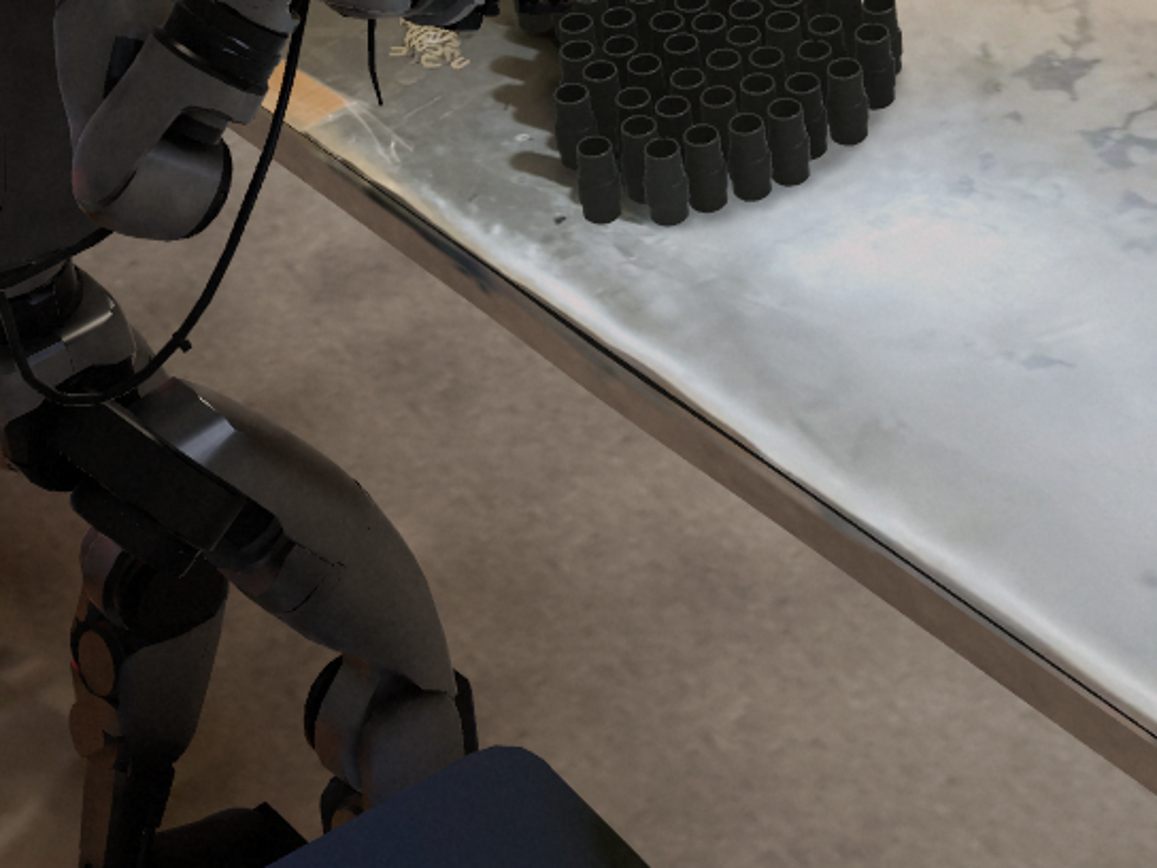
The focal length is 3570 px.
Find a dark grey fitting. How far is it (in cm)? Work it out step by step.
Pixel: (594, 152)
Endpoints: (593, 136), (603, 224)
Apparent span = √((603 - 593)² + (224 - 136)²) = 89 px
True span ≈ 5.3 cm
Depth = focal length · true span / apparent span = 3570 · 5.3 / 89 = 212.6 cm
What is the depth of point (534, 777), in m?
2.41
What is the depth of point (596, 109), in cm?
213.7
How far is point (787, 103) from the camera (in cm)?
209.9
